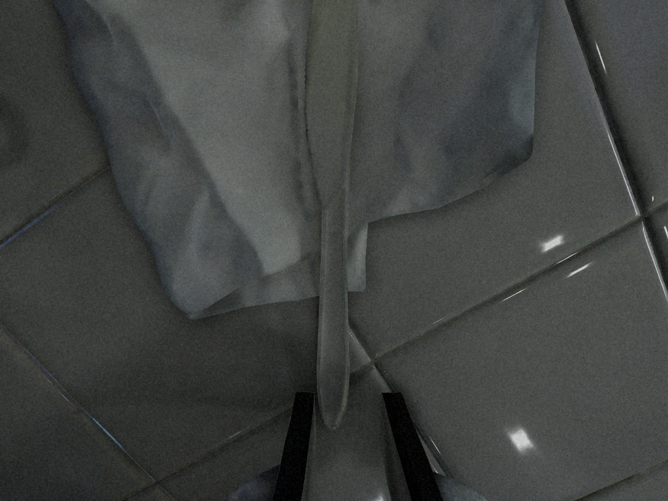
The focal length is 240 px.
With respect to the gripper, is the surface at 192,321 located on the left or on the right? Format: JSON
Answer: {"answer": "left"}
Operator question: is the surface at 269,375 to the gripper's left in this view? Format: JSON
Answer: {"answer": true}
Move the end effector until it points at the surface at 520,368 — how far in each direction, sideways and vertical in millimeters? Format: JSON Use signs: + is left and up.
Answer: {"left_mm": -70, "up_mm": 10}
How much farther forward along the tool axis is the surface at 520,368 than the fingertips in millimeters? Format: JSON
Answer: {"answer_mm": 12}
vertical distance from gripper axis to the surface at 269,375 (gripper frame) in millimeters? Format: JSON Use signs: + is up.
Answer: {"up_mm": 8}
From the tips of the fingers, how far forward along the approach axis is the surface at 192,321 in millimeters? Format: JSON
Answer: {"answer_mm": 10}
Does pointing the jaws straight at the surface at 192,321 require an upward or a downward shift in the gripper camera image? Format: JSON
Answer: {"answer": "up"}
